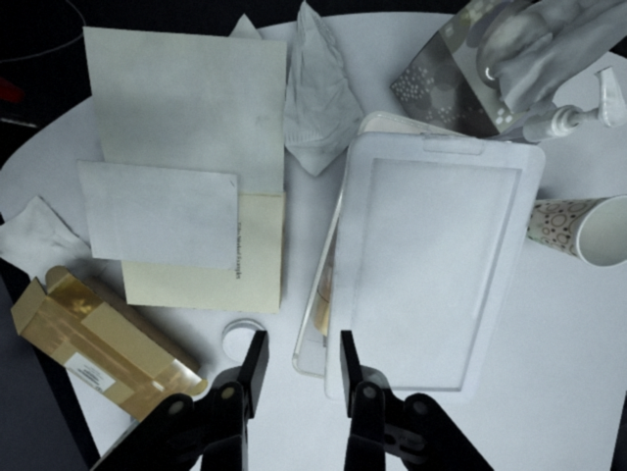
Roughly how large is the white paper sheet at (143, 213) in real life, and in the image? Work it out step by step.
Real size ≈ 21.5 cm
Opposite edges: (85, 208), (237, 221)
Apparent size = √((237 − 85)² + (221 − 208)²) = 153 px
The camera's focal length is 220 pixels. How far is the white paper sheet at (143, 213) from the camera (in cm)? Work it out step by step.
Depth = focal length × real size ÷ apparent size = 220 × 21.5 ÷ 153 = 30.9 cm
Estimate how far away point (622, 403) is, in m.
0.463
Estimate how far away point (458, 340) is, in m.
0.283
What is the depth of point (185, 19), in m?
0.899
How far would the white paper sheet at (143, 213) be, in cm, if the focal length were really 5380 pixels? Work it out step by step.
Depth = focal length × real size ÷ apparent size = 5380 × 21.5 ÷ 153 = 756.0 cm
